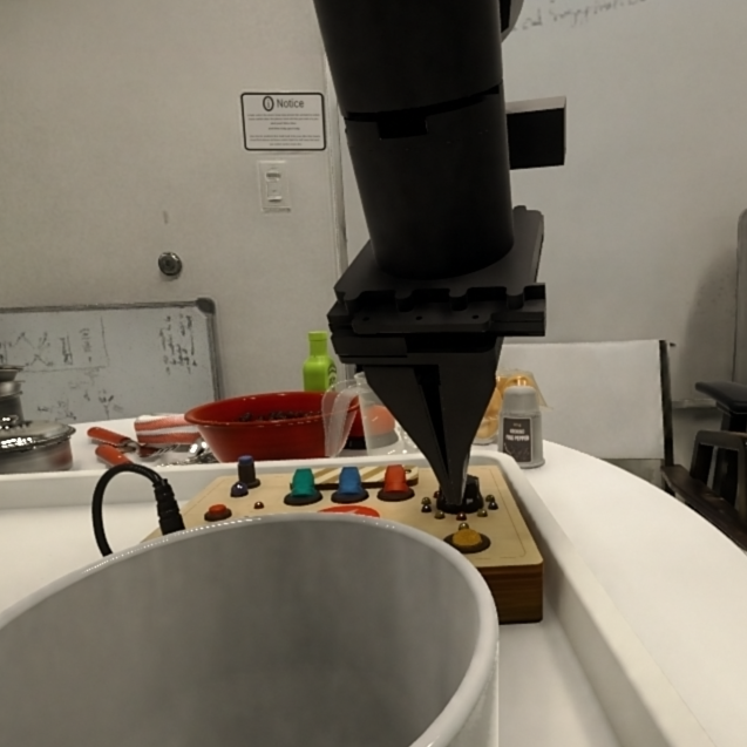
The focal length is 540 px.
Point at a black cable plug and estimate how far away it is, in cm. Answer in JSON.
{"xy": [172, 516], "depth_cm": 24.3}
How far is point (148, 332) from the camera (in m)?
1.397
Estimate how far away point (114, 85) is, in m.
1.295
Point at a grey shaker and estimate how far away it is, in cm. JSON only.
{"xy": [525, 428], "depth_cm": 47.1}
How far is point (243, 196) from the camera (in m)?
1.352
